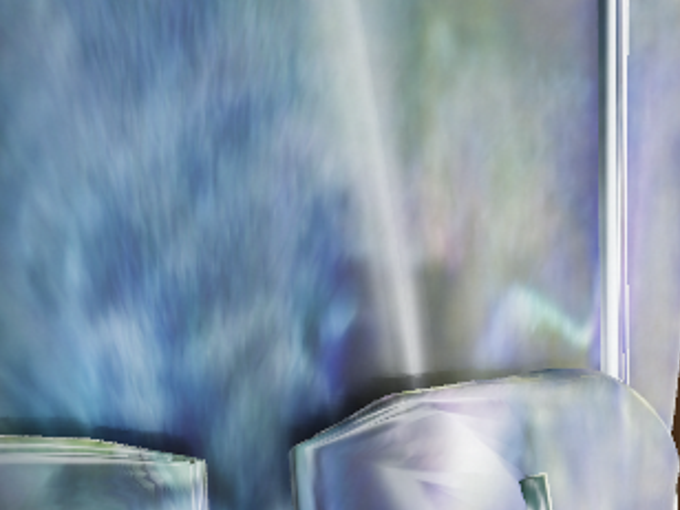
Operator: Need depth of the spot at pixel <502, 171> from the camera. Answer in centimetres. Round it.
Robot: The depth is 16 cm.
Operator: Compute the norm of the vector from the spot at pixel <592, 177> to the spot at pixel <135, 193>. Answer in centimetres. Round it.
Robot: It's about 5 cm.
Operator: Are the camera and the spot at pixel <643, 195> separated by more than 10 cm? Yes or no?
Robot: Yes.
Operator: So how far is the spot at pixel <643, 195> from the spot at pixel <484, 246> in centimetres? Round it.
Robot: 3 cm
Operator: Need the closer of the spot at pixel <592, 177> and the spot at pixel <135, 193> to the camera.
Robot: Looks like the spot at pixel <135, 193>.
Operator: Guess how far the spot at pixel <288, 292> is from the lens. Answer in centimetres. Round it.
Robot: 14 cm from the camera.
